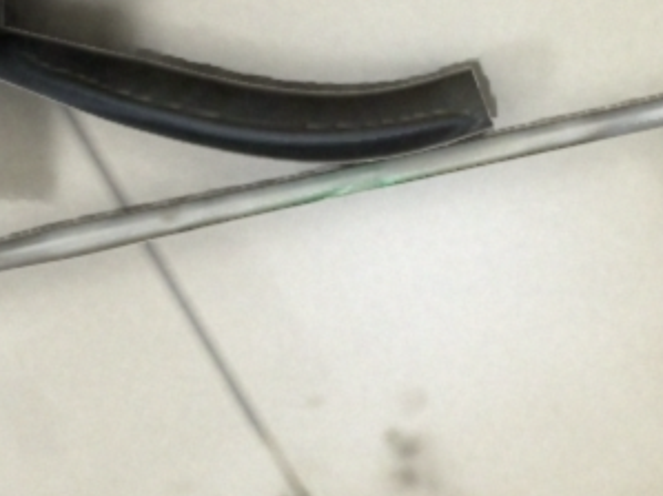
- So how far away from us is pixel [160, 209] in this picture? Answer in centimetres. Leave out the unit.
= 22.9
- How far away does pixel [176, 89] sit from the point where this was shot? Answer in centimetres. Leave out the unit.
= 21.7
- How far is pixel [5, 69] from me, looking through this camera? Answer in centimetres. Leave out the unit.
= 22.1
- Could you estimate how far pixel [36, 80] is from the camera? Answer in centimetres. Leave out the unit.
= 22.1
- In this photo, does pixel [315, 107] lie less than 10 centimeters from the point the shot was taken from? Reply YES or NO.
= NO
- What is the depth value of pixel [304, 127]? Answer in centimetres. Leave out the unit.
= 21.5
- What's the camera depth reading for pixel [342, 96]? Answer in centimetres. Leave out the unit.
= 21.7
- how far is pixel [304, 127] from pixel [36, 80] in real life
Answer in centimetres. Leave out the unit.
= 4.7
